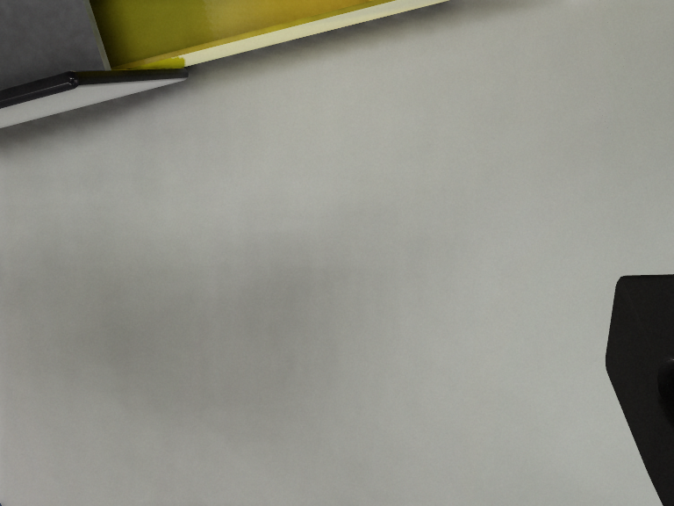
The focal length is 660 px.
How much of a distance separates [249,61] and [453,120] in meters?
0.074

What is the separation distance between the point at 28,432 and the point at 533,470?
216mm

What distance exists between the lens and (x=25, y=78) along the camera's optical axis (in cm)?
18.0

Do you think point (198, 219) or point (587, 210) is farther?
point (198, 219)

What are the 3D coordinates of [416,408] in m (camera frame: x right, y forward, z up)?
(0.032, 0.260, -0.062)

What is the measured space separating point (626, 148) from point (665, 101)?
19 millimetres

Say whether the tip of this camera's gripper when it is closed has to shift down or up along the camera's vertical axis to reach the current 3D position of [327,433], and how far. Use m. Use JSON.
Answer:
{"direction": "down", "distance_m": 0.064}

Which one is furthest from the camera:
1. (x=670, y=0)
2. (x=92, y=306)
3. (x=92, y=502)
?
(x=92, y=502)

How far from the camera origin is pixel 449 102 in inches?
8.89

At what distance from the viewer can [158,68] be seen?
0.692ft

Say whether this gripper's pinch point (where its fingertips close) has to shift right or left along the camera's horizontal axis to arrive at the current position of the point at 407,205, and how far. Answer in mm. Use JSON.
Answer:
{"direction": "right", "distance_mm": 31}

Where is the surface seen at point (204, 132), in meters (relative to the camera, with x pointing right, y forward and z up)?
(-0.048, 0.241, 0.044)

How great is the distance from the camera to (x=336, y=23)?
7.91 inches

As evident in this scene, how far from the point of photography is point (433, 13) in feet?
0.717

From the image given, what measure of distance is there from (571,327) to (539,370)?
0.068ft

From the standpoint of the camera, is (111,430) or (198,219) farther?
(111,430)

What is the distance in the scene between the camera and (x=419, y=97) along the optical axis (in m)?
0.227

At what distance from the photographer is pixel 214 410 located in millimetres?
273

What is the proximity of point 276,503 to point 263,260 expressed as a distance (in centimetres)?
10.9

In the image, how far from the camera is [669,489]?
7.7 cm

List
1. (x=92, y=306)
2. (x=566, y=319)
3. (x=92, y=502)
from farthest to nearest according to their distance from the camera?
(x=92, y=502)
(x=92, y=306)
(x=566, y=319)

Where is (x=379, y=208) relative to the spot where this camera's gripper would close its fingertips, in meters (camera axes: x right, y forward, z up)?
(0.021, 0.146, 0.026)

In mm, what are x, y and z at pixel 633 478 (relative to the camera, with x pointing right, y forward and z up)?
(115, 255, -88)

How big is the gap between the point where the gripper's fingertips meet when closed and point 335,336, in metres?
0.164

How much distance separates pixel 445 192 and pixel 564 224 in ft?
0.142

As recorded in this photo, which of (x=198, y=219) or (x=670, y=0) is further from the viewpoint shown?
(x=198, y=219)

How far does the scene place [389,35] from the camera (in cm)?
22.2
